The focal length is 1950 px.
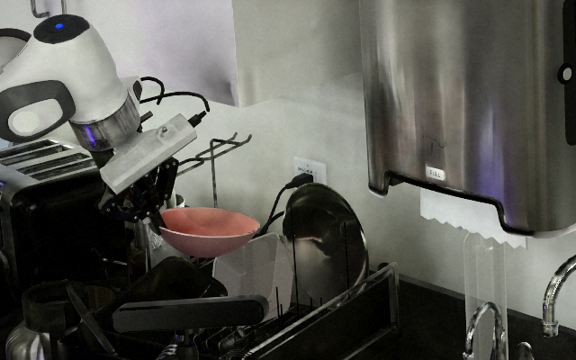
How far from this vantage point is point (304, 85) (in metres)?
2.750

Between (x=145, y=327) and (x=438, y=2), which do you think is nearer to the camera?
(x=145, y=327)

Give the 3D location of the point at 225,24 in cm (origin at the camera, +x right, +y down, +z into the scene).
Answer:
(-8.5, -21.1, 265.2)

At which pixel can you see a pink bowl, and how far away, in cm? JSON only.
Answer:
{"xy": [203, 226], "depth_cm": 277.2}

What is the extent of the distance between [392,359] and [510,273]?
0.229 m

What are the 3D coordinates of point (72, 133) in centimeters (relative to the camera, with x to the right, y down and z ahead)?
(-39.7, -8.5, 359.9)

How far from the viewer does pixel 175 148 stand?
2523 mm

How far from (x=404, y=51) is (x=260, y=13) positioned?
21.6 centimetres

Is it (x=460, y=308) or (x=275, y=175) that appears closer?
(x=460, y=308)

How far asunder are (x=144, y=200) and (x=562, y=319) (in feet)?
2.068

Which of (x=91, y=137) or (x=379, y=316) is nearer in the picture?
(x=91, y=137)

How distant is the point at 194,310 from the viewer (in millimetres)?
2166

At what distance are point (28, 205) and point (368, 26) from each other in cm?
85.2

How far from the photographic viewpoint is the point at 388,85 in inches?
103.62

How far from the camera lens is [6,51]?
2527 mm

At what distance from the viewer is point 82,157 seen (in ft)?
11.307

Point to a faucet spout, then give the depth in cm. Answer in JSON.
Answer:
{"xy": [554, 287], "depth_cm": 250.8}

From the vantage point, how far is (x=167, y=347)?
2584mm

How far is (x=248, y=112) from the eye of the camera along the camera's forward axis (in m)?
3.196
